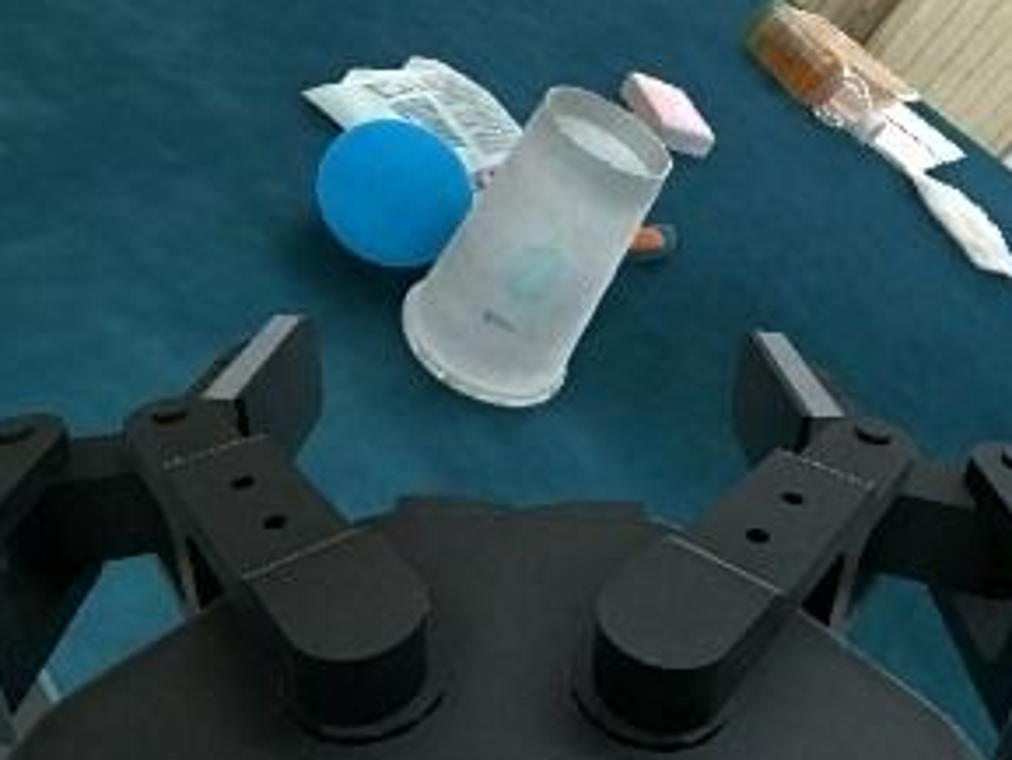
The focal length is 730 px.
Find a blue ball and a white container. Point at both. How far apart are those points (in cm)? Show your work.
Blue ball: pixel (414, 180), depth ≈ 27.6 cm
White container: pixel (548, 222), depth ≈ 24.7 cm
Gap in the image plane ≈ 5.5 cm
Depth gap = 27.6 - 24.7 = 2.9 cm
Distance = √(gap in the image plane² + depth gap²) = √(5.5² + 2.9²) = 6.2 cm
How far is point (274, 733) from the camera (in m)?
0.060
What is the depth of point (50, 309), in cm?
23.1
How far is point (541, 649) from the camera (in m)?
0.069
